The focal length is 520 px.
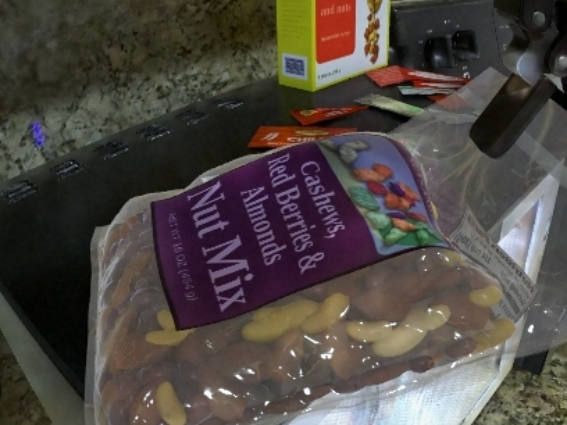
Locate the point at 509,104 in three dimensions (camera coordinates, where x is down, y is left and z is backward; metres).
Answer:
(-0.041, -0.082, -0.178)

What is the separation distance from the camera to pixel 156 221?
19.5cm

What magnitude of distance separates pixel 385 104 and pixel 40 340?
33.3 cm

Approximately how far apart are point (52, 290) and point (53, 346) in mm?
43

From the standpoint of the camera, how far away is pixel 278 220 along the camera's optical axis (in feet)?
0.580

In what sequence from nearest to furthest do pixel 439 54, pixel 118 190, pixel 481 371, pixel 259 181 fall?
pixel 259 181 → pixel 118 190 → pixel 481 371 → pixel 439 54

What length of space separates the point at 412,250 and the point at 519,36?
8.8 centimetres

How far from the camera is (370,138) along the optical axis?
20.5cm

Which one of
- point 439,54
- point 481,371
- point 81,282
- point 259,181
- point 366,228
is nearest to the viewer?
point 366,228

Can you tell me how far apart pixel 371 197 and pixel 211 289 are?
0.062 metres

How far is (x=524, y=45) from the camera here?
16.3 cm

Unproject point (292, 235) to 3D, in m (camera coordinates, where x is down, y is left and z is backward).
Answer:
(0.008, -0.003, -0.172)

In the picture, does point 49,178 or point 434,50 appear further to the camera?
point 434,50

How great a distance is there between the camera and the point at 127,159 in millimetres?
382

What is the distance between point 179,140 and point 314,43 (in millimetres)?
162

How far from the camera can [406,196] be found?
0.182 meters

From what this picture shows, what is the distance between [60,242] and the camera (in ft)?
0.941

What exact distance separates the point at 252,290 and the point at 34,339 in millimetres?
129

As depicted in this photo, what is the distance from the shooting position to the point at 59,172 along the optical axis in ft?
1.218

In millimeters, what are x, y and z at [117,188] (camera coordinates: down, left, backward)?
(-17, 112, -341)

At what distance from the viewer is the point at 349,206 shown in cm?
17.5

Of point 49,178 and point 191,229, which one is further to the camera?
point 49,178

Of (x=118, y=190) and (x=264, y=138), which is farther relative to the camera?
(x=264, y=138)
